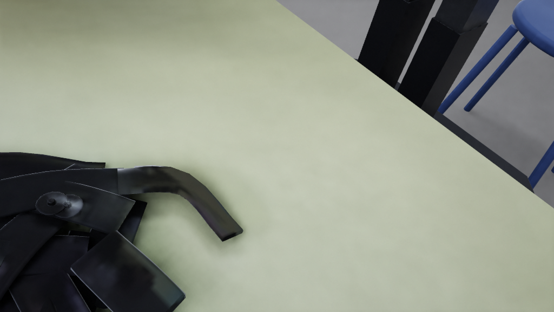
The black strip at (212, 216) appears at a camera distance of 13 cm.
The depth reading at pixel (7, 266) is 11 cm.
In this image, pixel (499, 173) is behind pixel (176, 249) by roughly 5 cm.
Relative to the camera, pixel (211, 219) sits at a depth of 13 cm.
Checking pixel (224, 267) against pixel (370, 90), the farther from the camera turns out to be pixel (370, 90).
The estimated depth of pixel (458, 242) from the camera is 15 cm.
